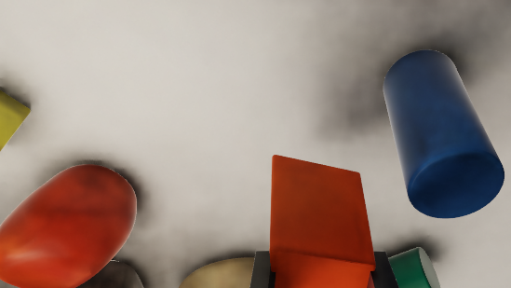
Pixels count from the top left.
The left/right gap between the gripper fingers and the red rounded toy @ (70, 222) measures 10.4 centimetres to the left.
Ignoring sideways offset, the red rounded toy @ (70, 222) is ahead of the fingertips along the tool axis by 4.1 centimetres.
